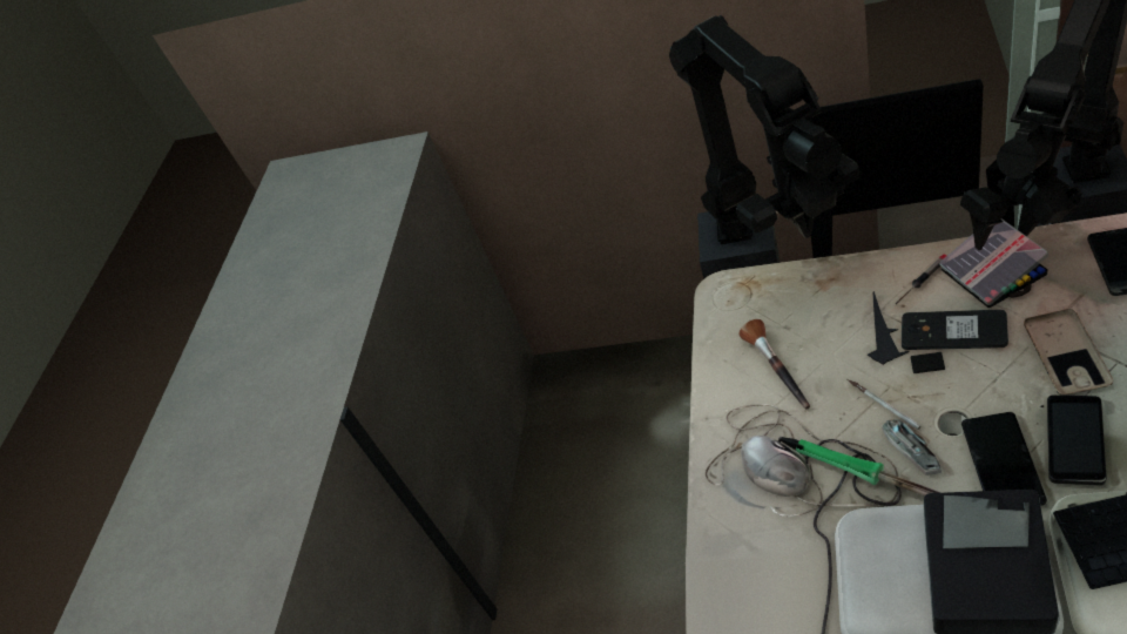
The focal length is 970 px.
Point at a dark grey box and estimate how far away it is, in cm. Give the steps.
Position in the image: (979, 533)
Edges: (928, 569), (1049, 559)
Span in the image = √((1049 - 928)² + (569 - 559)²) = 121 px
Actual span ≈ 14.2 cm
Depth = focal length × actual span / span in the image = 970 × 14.2 / 121 = 113.8 cm
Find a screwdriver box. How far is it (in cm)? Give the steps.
Position in the image: (963, 267)
Edges: (969, 236), (1026, 293)
Span in the image = √((1026 - 969)² + (293 - 236)²) = 81 px
Actual span ≈ 13.8 cm
Depth = focal length × actual span / span in the image = 970 × 13.8 / 81 = 165.3 cm
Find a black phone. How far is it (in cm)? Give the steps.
Position in the image: (953, 324)
Edges: (901, 330), (1007, 328)
Span in the image = √((1007 - 901)² + (330 - 328)²) = 106 px
Actual span ≈ 15.8 cm
Depth = focal length × actual span / span in the image = 970 × 15.8 / 106 = 144.6 cm
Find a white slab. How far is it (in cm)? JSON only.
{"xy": [877, 572], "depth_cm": 127.2}
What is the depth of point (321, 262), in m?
1.97
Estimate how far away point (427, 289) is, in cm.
209.1
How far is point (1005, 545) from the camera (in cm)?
120.0
